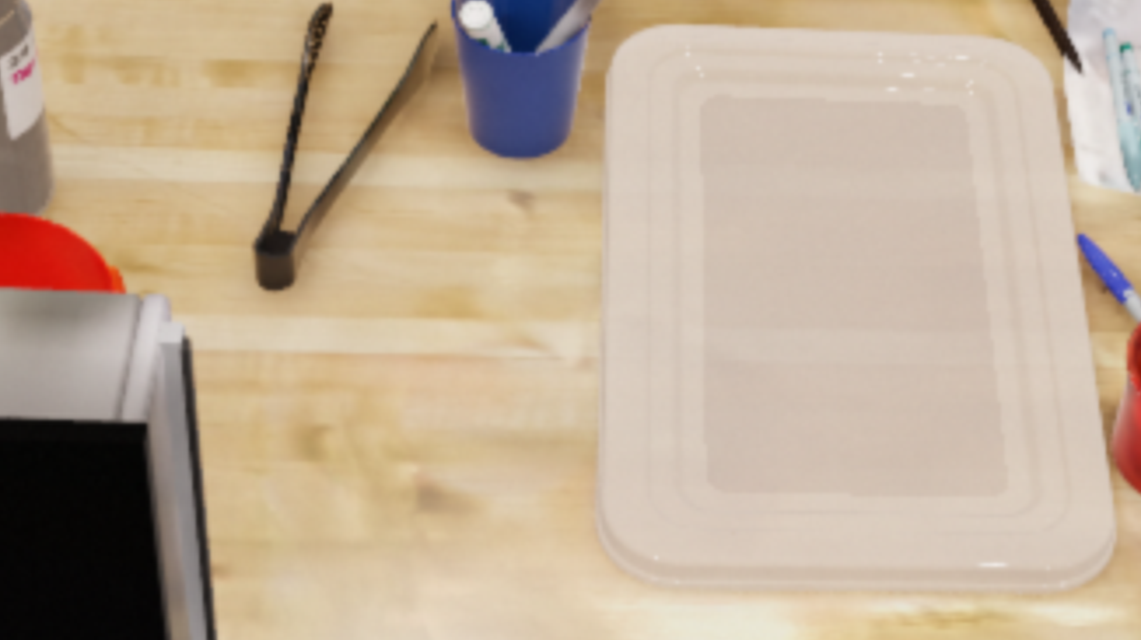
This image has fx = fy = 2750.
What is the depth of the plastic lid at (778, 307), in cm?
157.5
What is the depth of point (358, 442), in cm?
147.9
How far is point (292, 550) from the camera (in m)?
1.423
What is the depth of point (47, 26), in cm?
167.8
